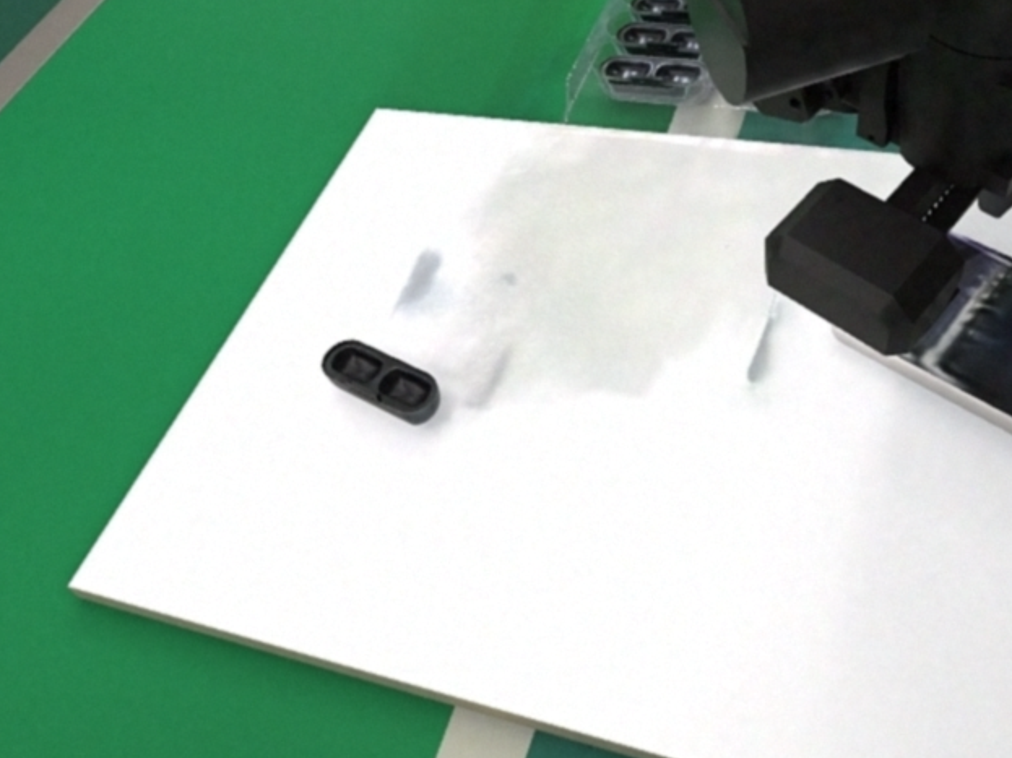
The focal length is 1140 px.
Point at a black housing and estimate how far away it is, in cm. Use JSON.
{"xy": [405, 385], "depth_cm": 54.0}
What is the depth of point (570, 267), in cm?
58.7
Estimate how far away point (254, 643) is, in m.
0.480
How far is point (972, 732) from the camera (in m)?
0.402
